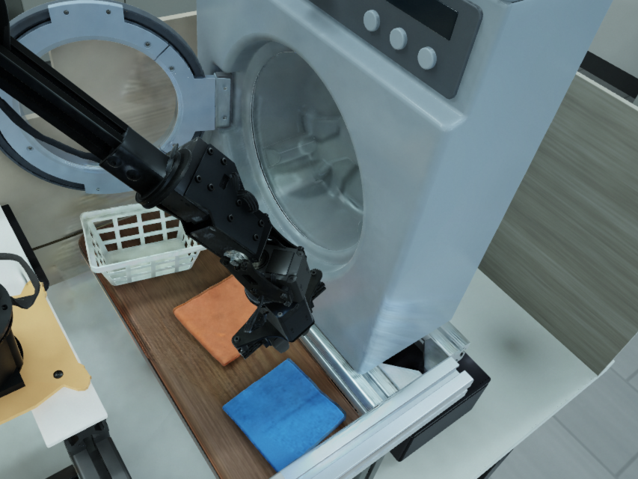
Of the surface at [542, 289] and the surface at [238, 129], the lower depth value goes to the surface at [238, 129].
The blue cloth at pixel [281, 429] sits 24.9 in from the camera.
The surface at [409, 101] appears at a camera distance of 17.2 in.
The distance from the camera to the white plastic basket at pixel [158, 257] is 28.1 in.
